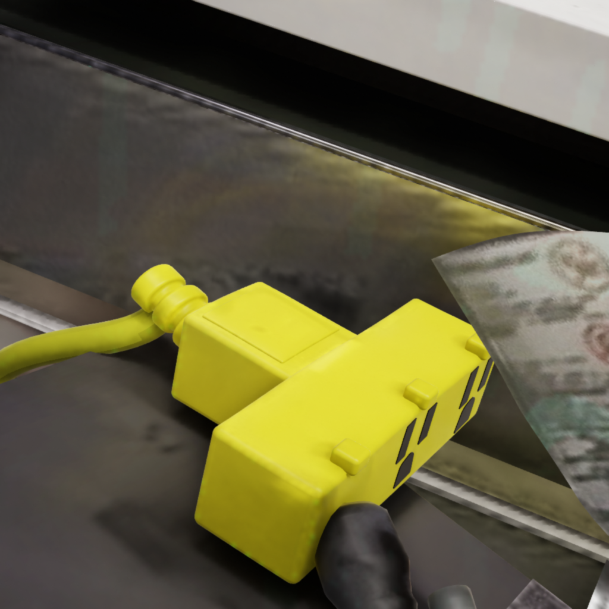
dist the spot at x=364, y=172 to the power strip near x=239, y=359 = 9 centimeters.
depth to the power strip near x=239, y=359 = 28 centimeters.
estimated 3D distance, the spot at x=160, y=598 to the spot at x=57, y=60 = 20 centimeters.
